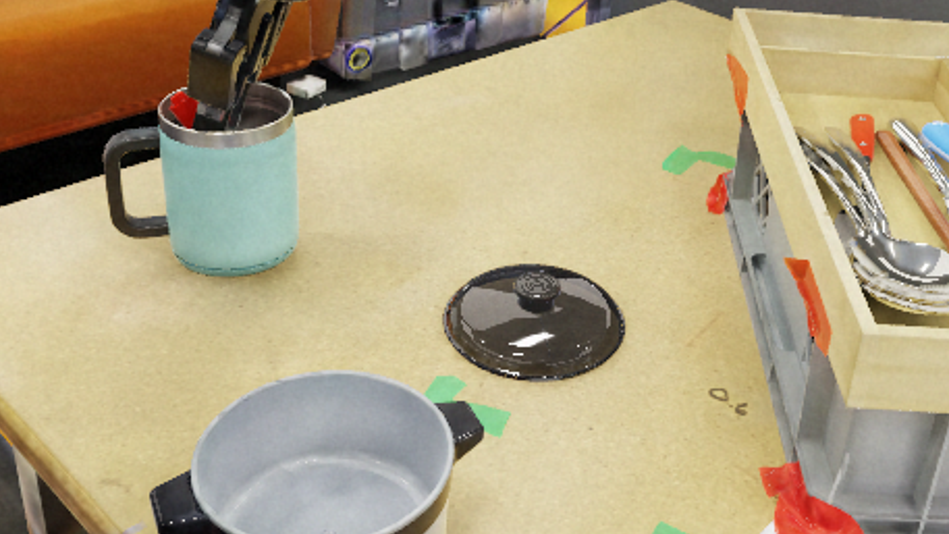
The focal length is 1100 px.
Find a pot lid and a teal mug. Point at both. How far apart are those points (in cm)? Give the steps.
Pot lid: at (574, 333), depth ≈ 71.3 cm
Teal mug: at (248, 206), depth ≈ 74.3 cm
Offset across the image ≈ 23.5 cm
Depth offset = 74.3 - 71.3 = 3.0 cm
Distance = √(offset across the image² + depth offset²) = √(23.5² + 3.0²) = 23.7 cm
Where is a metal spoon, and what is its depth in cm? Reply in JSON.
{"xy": [889, 269], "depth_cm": 59.5}
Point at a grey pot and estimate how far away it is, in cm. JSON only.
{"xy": [331, 520], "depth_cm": 57.3}
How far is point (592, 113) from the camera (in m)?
1.062
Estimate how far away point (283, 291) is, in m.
0.757
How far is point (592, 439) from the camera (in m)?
0.651
